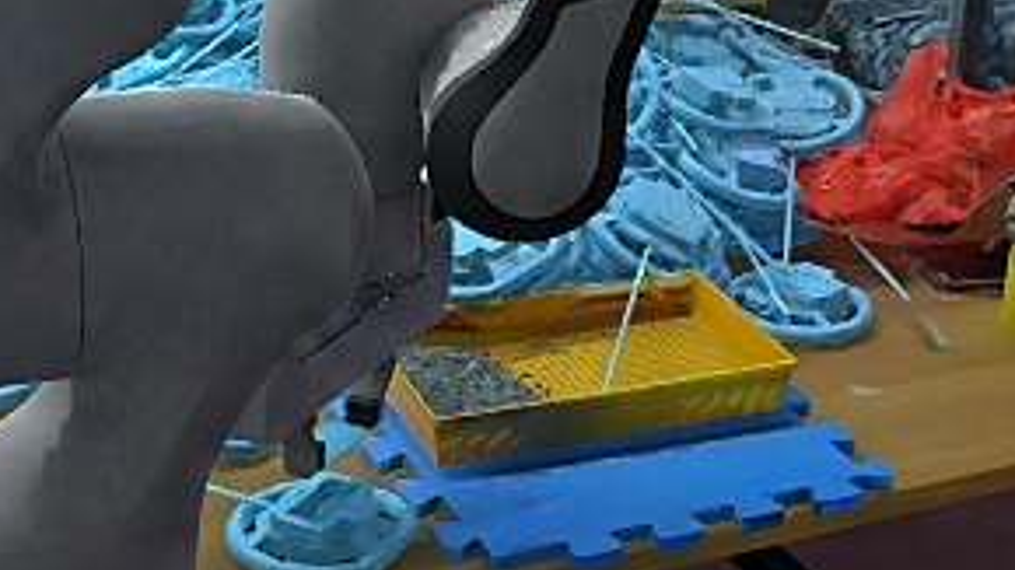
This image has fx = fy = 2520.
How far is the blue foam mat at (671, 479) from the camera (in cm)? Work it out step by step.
Actual span ≈ 30.1 cm
Edges: (395, 489), (888, 472)
Apparent span = √((888 - 395)² + (489 - 472)²) = 493 px
Distance = focal length × actual span / apparent span = 2520 × 30.1 / 493 = 153.9 cm
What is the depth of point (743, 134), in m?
1.851
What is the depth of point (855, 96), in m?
1.938
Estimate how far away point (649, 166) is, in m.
1.843
